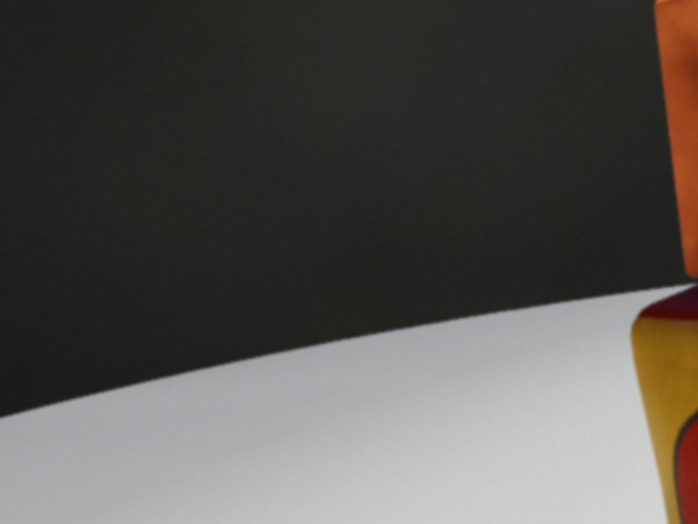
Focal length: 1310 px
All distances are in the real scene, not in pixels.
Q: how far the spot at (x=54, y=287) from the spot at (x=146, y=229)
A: 7.8cm.
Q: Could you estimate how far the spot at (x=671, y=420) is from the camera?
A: 24.5cm.
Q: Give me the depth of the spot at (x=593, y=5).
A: 108.1cm.
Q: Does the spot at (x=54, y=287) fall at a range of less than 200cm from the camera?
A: Yes.
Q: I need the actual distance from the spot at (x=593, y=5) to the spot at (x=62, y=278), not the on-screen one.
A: 47.9cm.
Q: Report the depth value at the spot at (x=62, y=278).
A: 95.0cm.
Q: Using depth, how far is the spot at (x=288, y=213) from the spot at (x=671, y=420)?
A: 76.7cm.
